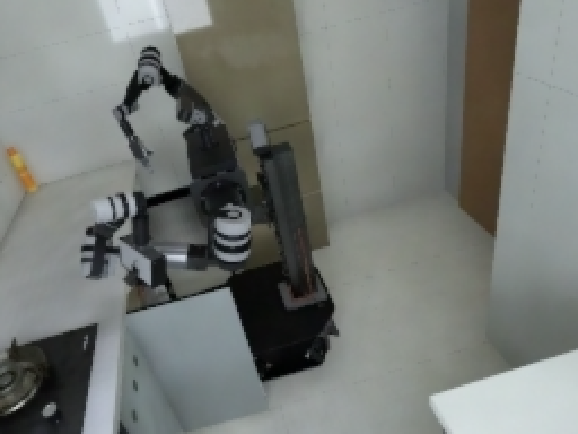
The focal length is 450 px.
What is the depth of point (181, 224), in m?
2.300
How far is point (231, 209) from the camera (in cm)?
128.1
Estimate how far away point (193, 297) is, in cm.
152.3
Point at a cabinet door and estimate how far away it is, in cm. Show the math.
Position in the image: (202, 374)
Edges: (153, 374), (247, 344)
Apparent size = sqrt((247 - 153)^2 + (374 - 344)^2) = 99 px
Actual size: about 37.4 cm
Distance from the camera = focal length * actual size / apparent size = 450 * 37.4 / 99 = 170.0 cm
